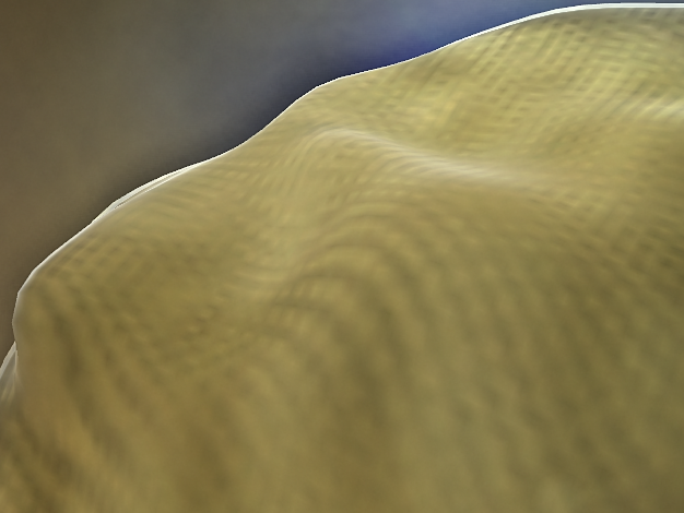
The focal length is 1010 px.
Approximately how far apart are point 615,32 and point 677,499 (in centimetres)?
5.1

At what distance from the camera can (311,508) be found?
0.079 metres

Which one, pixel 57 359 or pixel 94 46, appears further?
pixel 94 46

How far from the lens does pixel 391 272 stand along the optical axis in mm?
75

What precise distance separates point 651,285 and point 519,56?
0.118 feet

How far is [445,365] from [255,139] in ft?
0.114

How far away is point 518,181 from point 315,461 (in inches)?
1.09

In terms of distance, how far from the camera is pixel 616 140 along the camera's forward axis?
0.085 m

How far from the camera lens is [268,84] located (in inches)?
4.61

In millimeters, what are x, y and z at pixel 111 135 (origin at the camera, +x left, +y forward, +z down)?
(25, 110, -13)

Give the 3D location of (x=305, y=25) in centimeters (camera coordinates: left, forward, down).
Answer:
(0.4, 11.6, -2.7)

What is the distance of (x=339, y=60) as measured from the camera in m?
0.118

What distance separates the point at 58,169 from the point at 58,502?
0.118ft

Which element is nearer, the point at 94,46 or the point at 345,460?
the point at 345,460

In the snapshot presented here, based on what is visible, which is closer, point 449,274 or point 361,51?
point 449,274

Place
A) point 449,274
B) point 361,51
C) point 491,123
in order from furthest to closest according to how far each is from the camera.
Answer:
1. point 361,51
2. point 491,123
3. point 449,274

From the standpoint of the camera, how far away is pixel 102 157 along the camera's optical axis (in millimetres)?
110

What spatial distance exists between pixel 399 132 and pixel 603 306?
31mm

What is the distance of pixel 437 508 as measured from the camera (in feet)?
0.253

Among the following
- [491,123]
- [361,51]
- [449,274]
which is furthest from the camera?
[361,51]

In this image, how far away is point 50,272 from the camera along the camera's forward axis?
0.286 ft

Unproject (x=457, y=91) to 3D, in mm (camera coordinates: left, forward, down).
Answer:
(-11, 99, -16)

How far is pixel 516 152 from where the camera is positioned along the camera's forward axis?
0.090 metres
